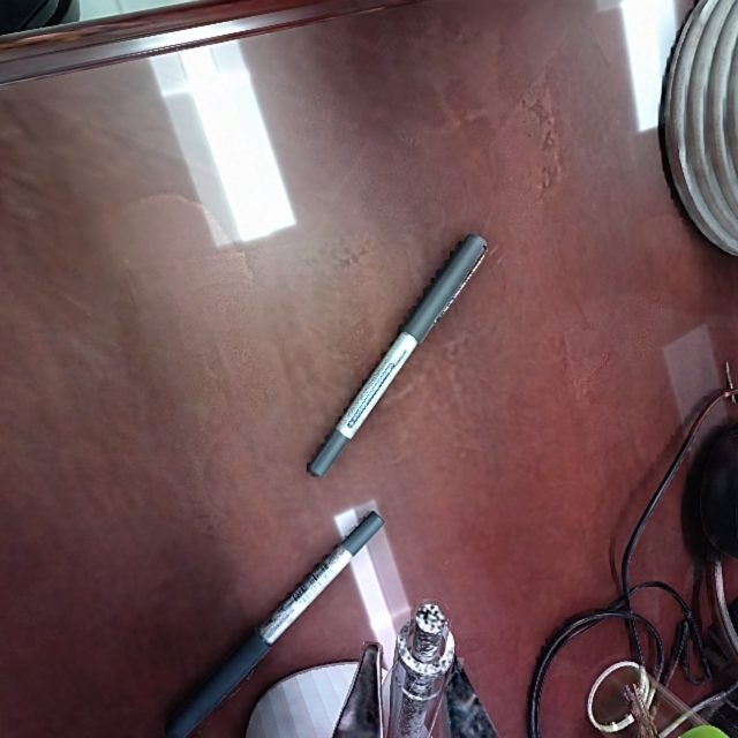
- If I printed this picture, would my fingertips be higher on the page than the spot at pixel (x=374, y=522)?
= no
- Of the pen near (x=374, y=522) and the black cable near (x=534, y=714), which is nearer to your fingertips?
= pen
